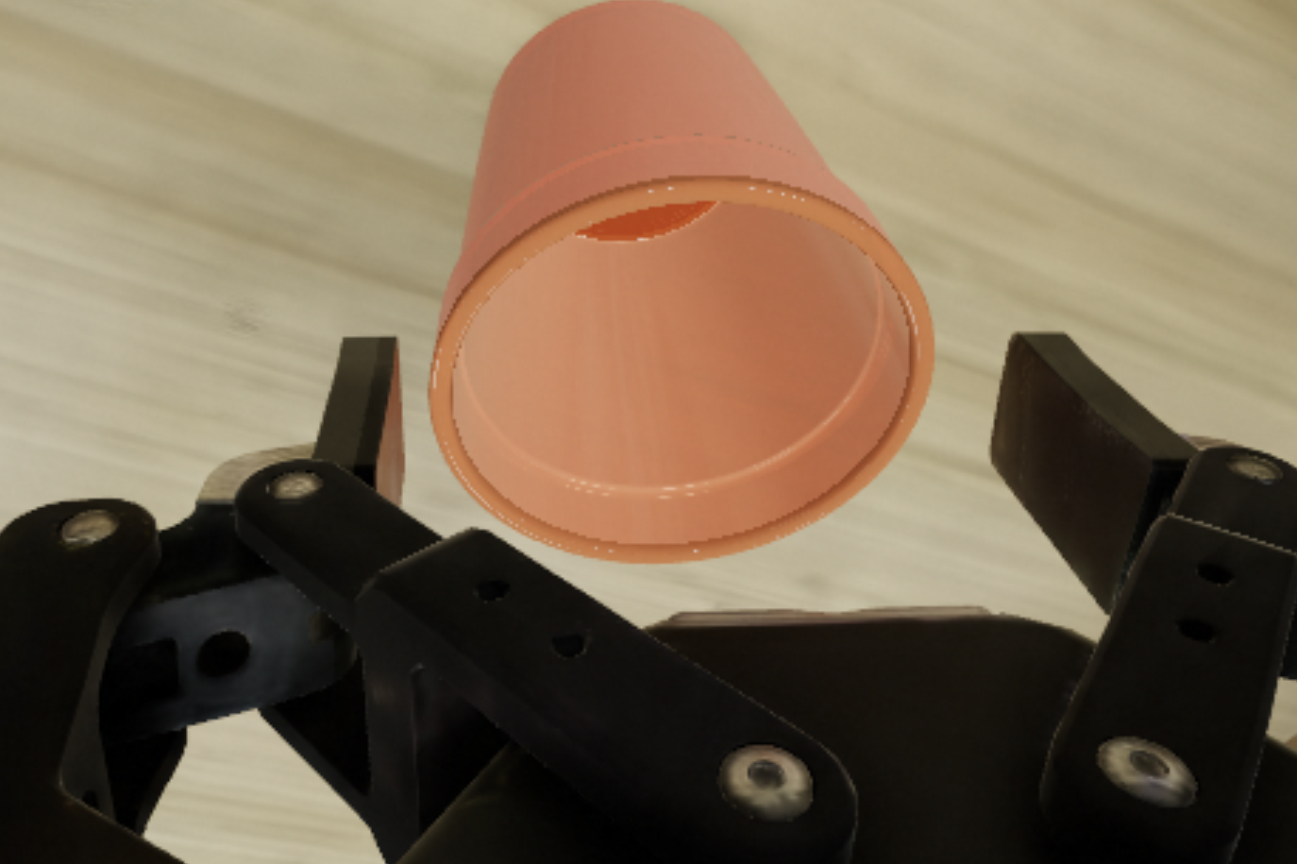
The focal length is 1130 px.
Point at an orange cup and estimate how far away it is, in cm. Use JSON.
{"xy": [732, 358], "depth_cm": 21.7}
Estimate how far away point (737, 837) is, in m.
0.069
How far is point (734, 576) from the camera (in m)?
0.328
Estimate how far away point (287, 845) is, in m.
0.406
